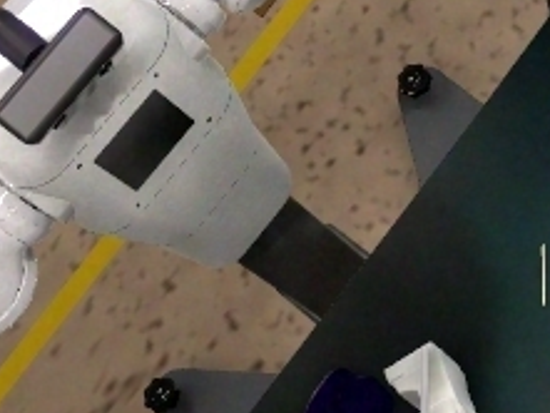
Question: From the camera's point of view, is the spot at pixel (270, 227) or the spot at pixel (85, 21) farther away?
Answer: The spot at pixel (270, 227), I'd say.

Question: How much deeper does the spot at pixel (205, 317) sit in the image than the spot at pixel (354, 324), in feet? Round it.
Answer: 3 feet.

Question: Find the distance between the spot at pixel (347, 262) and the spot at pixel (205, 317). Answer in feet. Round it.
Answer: My estimate is 3 feet.

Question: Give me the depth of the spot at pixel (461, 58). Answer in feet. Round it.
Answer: Maybe 9 feet.

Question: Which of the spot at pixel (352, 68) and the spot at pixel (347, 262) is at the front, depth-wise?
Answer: The spot at pixel (347, 262) is the nearer one.

